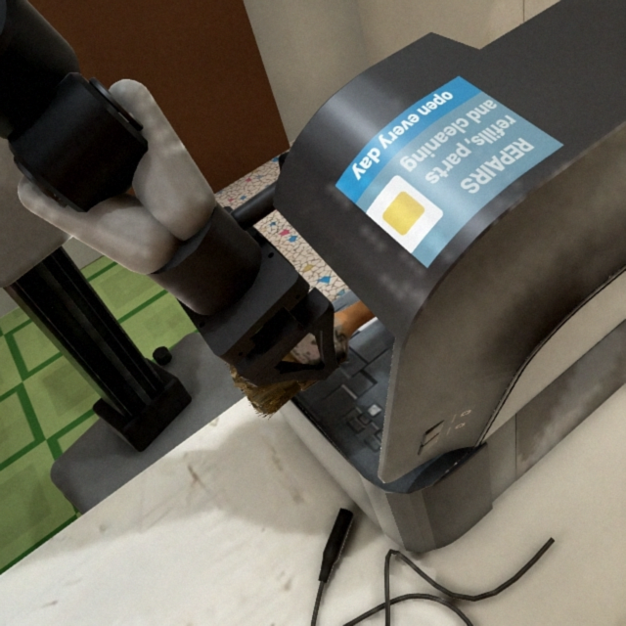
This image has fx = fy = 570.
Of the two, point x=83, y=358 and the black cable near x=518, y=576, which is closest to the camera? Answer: black cable near x=518, y=576
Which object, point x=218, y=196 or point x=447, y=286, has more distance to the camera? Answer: point x=218, y=196
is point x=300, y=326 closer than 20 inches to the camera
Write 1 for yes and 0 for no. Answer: 1
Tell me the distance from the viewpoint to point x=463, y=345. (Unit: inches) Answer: 9.0
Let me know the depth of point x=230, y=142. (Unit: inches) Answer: 84.9
